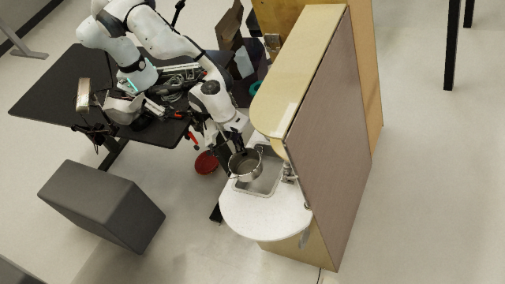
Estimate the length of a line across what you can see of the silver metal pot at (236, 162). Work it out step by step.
Actual span ≈ 13.5 cm
Edges: (228, 164), (262, 164)
Apparent span = 262 - 228 = 34 px
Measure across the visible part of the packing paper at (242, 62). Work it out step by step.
Actual span ≈ 17.4 cm
Edges: (237, 49), (248, 74)
Apparent span = √((248 - 237)² + (74 - 49)²) = 27 px
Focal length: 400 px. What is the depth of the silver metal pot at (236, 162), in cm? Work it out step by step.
Depth = focal length · actual span / apparent span = 400 · 13.5 / 34 = 158.8 cm
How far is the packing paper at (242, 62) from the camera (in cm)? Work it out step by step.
Depth = focal length · actual span / apparent span = 400 · 17.4 / 27 = 257.8 cm
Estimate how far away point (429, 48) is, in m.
2.518
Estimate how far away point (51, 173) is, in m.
2.899
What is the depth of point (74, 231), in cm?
246.9
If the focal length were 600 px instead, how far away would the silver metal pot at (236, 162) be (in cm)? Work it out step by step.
Depth = focal length · actual span / apparent span = 600 · 13.5 / 34 = 238.2 cm
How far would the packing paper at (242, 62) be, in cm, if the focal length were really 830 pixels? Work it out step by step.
Depth = focal length · actual span / apparent span = 830 · 17.4 / 27 = 534.9 cm
